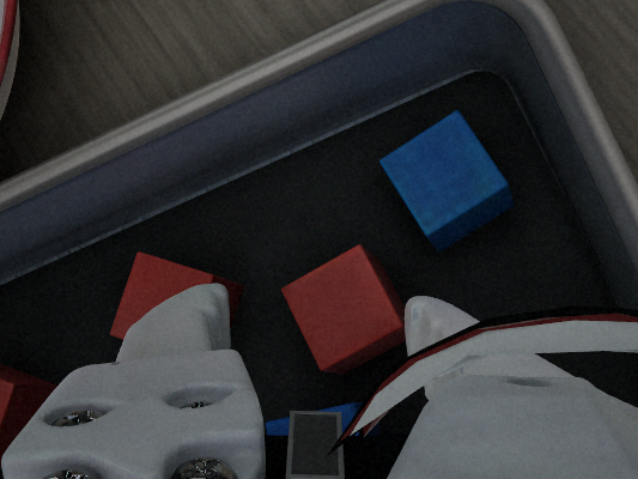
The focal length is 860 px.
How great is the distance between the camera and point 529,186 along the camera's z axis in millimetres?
188

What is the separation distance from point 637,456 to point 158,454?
0.037m

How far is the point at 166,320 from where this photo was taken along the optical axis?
0.127 metres

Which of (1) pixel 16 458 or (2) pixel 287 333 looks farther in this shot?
(2) pixel 287 333

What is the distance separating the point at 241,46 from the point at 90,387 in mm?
155

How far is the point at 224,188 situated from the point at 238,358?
0.127m

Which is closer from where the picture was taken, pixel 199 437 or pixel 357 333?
pixel 199 437

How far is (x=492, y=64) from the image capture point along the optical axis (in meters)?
0.194

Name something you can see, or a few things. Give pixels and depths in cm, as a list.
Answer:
- blue block (445, 175): 17.5 cm

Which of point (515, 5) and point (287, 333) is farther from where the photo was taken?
point (287, 333)

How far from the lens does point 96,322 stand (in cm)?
21.1

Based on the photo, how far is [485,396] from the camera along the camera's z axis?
72 mm

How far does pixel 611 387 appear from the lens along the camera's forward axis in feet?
0.577

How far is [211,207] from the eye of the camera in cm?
20.8

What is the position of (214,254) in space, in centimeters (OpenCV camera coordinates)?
(-2.5, 0.4, 20.6)

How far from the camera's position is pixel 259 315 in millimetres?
200

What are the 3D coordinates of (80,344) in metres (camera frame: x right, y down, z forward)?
(-0.059, 0.026, 0.211)

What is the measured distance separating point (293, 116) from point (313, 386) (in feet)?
0.201
